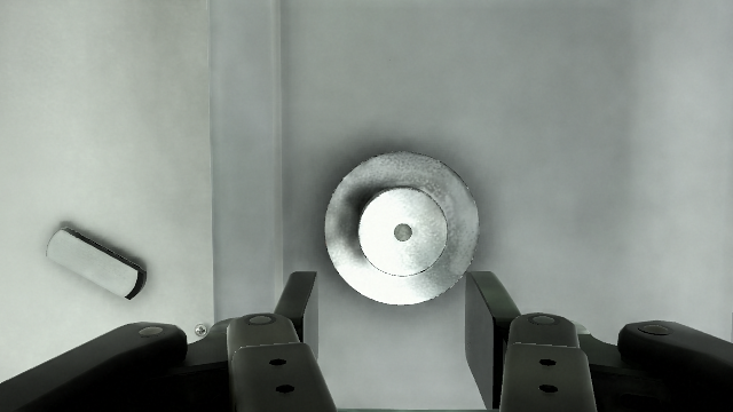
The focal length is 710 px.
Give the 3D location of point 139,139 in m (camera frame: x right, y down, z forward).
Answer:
(-0.123, -0.036, 0.380)

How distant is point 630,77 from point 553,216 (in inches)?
1.83

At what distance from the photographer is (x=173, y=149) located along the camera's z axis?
38.1 centimetres

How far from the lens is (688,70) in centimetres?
20.7

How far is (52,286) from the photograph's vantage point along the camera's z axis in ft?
1.282

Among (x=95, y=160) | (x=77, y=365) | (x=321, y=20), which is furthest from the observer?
(x=95, y=160)

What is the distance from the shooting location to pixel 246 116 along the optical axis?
204 millimetres

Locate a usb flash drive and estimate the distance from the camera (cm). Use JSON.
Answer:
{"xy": [105, 263], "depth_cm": 38.0}

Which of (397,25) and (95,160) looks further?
(95,160)

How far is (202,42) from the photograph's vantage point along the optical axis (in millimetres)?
374

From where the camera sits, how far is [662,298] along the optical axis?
215 mm

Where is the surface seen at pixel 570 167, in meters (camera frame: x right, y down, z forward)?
(0.061, -0.011, 0.210)

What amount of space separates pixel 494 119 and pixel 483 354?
0.083 meters

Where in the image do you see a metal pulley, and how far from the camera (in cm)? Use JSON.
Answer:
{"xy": [391, 228], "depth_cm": 19.5}

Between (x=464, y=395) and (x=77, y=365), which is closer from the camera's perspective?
(x=77, y=365)

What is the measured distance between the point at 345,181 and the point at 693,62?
108 millimetres

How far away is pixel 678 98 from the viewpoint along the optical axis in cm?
20.8

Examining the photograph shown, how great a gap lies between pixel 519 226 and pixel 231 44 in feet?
0.328

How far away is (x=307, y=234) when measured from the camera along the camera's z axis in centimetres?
21.1
